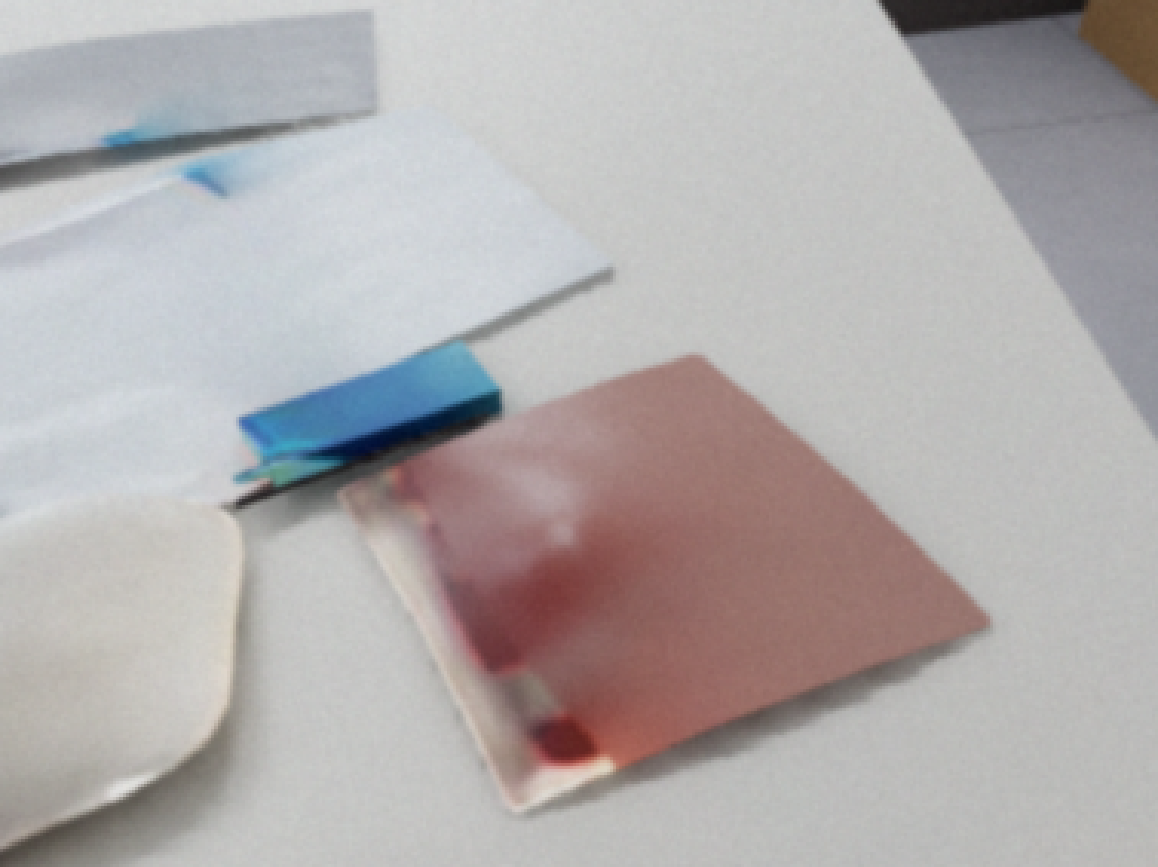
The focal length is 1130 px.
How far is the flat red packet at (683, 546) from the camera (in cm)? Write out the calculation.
Actual size ≈ 10.3 cm
Opposite edges: (429, 648), (850, 481)
Apparent size = √((850 − 429)² + (648 − 481)²) = 453 px
Distance from the camera = focal length × actual size ÷ apparent size = 1130 × 10.3 ÷ 453 = 25.7 cm
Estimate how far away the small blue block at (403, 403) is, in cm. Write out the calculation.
Actual size ≈ 6.5 cm
Opposite edges: (254, 457), (487, 373)
Apparent size = √((487 − 254)² + (457 − 373)²) = 248 px
Distance from the camera = focal length × actual size ÷ apparent size = 1130 × 6.5 ÷ 248 = 29.6 cm
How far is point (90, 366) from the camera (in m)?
0.330
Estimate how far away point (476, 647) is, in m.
0.233
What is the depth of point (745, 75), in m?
0.418
